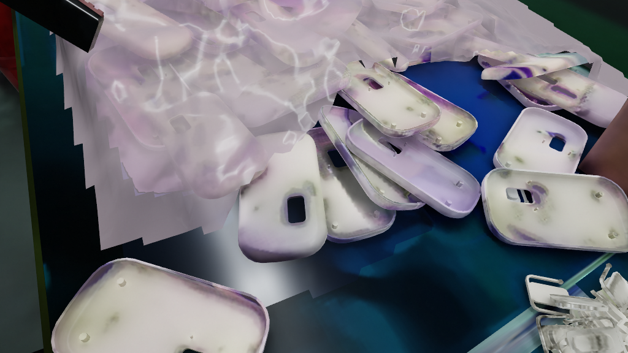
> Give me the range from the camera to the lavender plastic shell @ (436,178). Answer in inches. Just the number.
8.8
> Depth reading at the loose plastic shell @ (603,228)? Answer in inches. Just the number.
8.3
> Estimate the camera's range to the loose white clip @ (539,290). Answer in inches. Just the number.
7.2
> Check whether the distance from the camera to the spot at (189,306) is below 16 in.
Yes.
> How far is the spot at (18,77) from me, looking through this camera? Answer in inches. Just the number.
10.6
